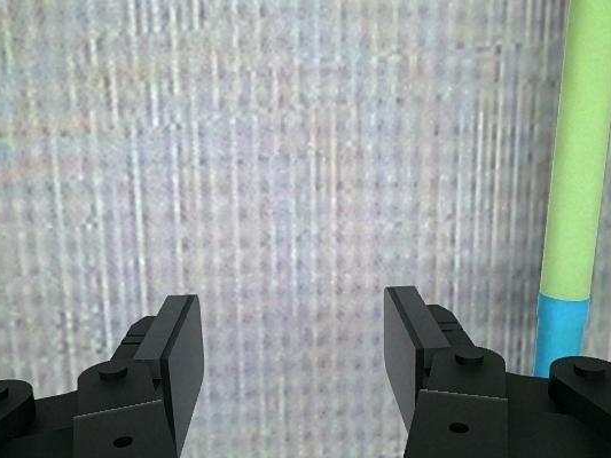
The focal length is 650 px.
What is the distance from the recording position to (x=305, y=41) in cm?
26.1

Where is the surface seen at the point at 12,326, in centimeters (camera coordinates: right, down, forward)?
(-12.5, 4.2, 27.6)

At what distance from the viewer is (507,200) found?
11.08 inches

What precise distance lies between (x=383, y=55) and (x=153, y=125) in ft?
0.321

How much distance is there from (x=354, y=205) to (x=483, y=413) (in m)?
0.193

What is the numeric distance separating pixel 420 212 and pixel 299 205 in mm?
52

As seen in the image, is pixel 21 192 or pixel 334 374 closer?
pixel 21 192

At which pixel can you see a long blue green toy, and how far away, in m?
(594,120), 0.228 m

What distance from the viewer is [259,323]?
11.19 inches

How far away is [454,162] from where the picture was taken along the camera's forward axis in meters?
0.276

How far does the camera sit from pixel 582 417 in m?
0.100

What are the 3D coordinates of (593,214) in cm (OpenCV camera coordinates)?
(10.4, -0.5, 23.6)

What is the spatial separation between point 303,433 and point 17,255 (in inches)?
5.78

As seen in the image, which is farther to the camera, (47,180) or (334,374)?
(334,374)

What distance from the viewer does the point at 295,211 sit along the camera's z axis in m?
0.275

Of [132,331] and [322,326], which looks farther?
[322,326]

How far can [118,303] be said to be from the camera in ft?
0.911

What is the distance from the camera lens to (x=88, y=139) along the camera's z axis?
0.263m
